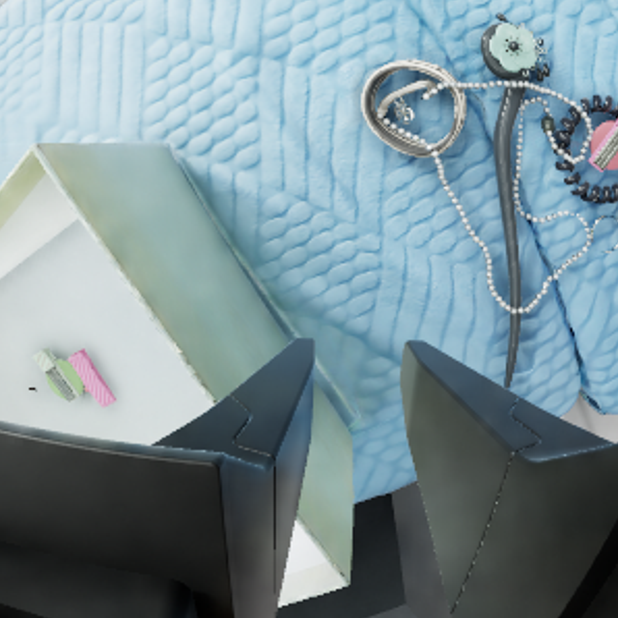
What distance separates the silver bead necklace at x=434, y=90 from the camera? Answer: around 19.4 centimeters
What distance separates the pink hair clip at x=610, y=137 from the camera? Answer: around 20.3 centimeters
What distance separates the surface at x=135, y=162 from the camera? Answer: around 18.4 centimeters
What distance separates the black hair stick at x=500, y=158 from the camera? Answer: around 21.1 centimeters
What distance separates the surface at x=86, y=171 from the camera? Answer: around 14.5 centimeters
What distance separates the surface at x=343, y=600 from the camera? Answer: around 33.7 centimeters
